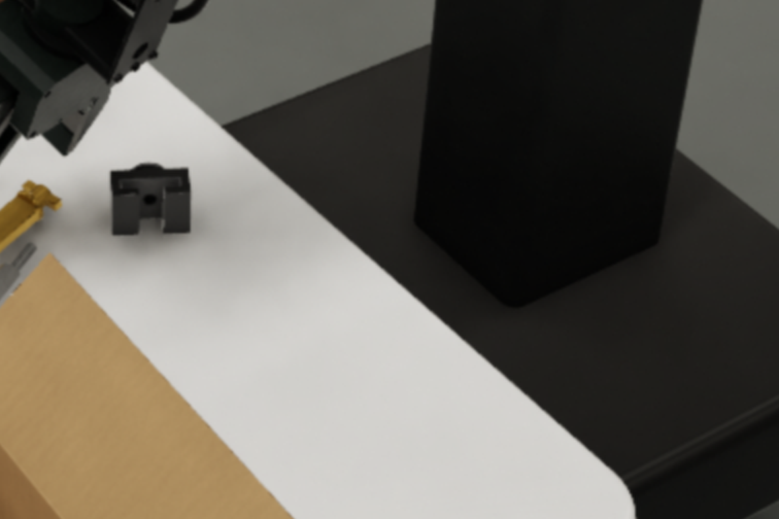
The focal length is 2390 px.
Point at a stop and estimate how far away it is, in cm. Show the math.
Position in the image: (142, 191)
Endpoints: (111, 198), (189, 198)
Size in pixels = 189 - 111 = 78 px
Real size: about 4.4 cm
Distance from the camera = focal length * real size / size in pixels = 2390 * 4.4 / 78 = 134.8 cm
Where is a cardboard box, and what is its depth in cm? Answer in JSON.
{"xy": [16, 459], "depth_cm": 106.4}
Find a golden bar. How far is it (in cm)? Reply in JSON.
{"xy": [2, 226], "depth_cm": 132.8}
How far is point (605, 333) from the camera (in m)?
2.077
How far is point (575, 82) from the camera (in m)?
1.965
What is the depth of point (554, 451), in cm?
121.6
